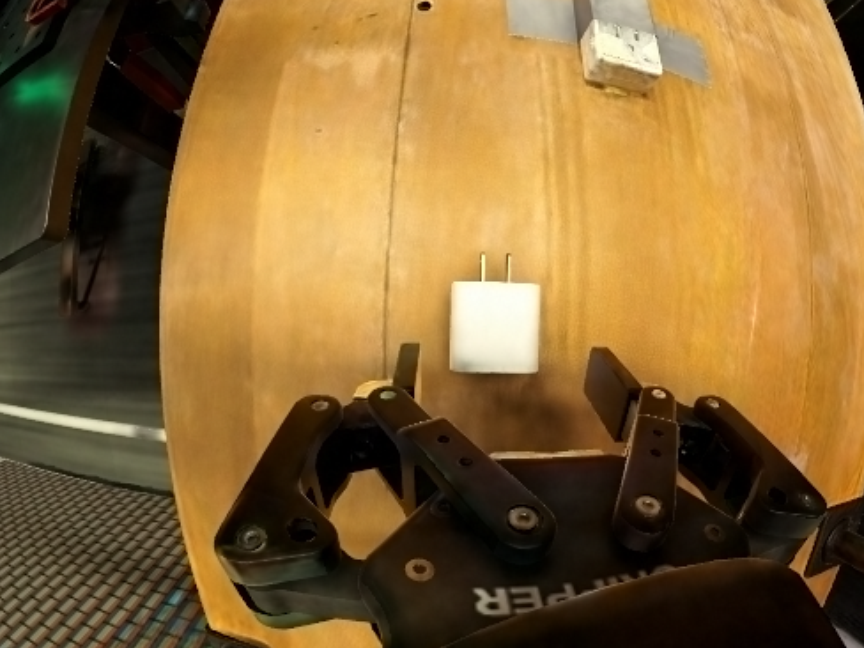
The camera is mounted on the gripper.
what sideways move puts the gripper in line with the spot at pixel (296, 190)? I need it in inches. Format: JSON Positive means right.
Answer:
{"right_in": -4.0}
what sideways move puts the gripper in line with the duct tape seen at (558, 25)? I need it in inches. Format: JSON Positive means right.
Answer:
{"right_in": 2.1}
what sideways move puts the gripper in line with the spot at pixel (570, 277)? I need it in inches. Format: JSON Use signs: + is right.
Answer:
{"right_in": 1.8}
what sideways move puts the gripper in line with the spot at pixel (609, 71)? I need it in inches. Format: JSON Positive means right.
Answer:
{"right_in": 2.9}
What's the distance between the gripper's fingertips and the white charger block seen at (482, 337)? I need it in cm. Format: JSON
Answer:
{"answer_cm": 2.1}
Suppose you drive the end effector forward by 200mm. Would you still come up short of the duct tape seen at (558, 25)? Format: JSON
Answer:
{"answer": false}
